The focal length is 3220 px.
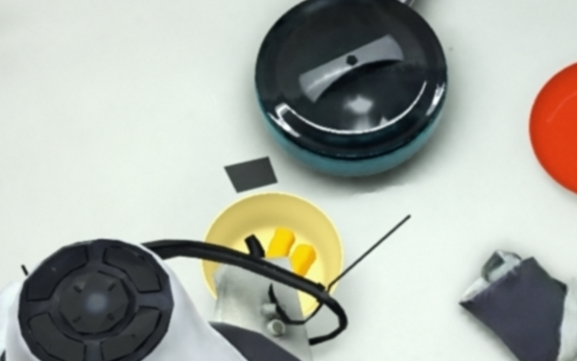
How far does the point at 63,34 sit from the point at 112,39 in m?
0.030

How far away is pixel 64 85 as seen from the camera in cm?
192.9

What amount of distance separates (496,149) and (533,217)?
4.9cm

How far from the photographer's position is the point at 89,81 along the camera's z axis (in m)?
1.929

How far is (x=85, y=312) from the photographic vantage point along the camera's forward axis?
55.35 inches

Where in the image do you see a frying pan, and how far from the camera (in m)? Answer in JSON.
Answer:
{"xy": [314, 76], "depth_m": 1.883}

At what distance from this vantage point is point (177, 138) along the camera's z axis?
1.913m

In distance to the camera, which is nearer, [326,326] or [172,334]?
[172,334]

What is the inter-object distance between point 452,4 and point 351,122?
4.73 inches

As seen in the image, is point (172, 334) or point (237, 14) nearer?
point (172, 334)

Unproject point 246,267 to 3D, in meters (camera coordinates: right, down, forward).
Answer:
(-0.020, 0.042, 1.571)

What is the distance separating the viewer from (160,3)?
1.951 m

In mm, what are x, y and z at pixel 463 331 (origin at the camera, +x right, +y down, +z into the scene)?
(101, 87, 1860)

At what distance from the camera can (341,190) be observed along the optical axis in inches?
74.73

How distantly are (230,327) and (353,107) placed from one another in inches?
17.31

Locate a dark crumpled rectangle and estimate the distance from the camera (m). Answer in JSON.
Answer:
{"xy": [533, 312], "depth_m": 1.858}

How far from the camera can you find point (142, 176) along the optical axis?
1903 millimetres

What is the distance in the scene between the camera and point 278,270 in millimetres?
1572
